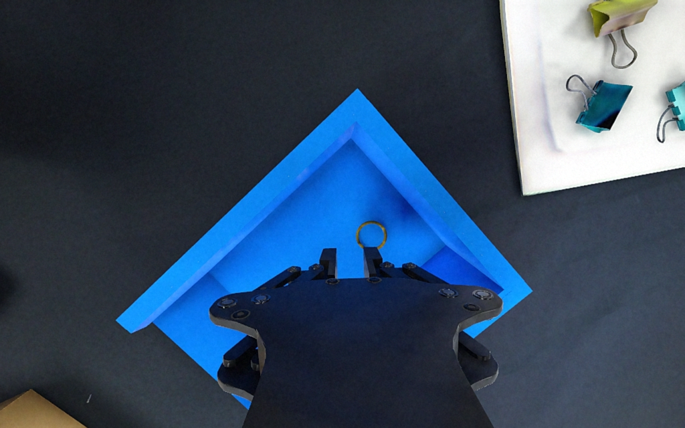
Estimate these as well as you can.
What 3D move, in the hand's own frame, puts the fingertips on the yellow binder clip at (617, 13)? Right: 0.145 m; up: 0.133 m; forward: 0.024 m
How far in front of the end effector tip, along its axis, is the teal binder clip at (600, 108)? 0.031 m
Before grasping point (313, 62), should you move the gripper right? Nope
I need to center on the teal binder clip at (600, 108). Shift left or right? Right
Lateral offset direction of point (606, 91) relative to the TCP: left or right? Right
